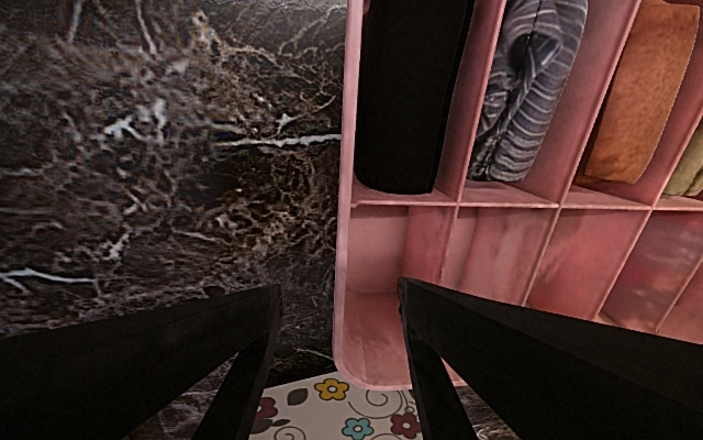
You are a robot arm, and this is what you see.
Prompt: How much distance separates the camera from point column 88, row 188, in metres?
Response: 0.175 metres.

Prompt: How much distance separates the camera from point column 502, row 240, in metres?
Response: 0.183 metres.

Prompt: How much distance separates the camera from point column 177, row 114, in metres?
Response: 0.164 metres.

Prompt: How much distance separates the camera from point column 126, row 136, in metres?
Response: 0.165 metres.

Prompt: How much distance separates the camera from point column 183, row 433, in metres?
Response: 0.278 metres.

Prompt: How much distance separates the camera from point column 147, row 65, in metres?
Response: 0.152 metres.

